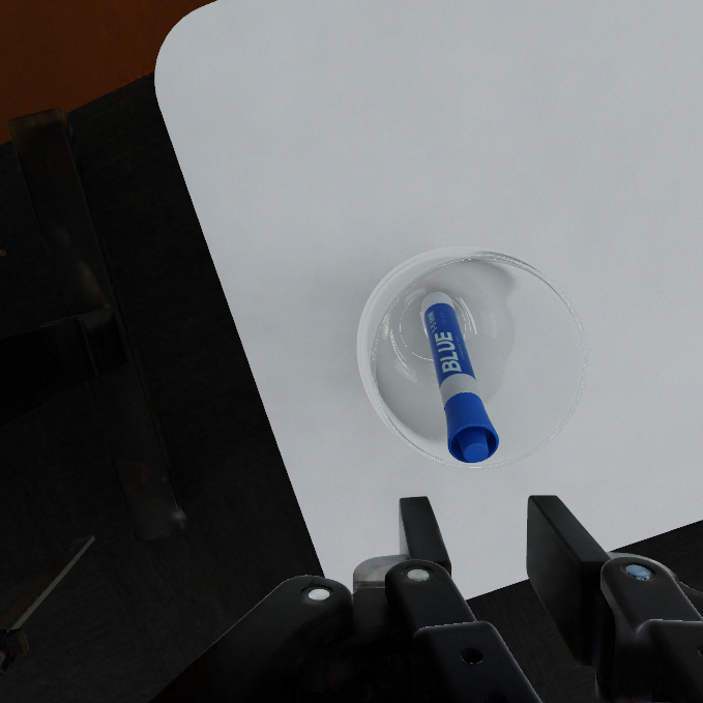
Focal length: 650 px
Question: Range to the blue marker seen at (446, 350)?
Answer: That's 28.9 cm.

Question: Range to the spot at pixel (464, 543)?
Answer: That's 37.8 cm.

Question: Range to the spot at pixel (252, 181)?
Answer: That's 34.2 cm.

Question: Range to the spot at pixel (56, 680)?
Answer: That's 106.9 cm.

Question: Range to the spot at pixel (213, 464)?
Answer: That's 101.7 cm.

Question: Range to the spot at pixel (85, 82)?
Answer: That's 91.9 cm.

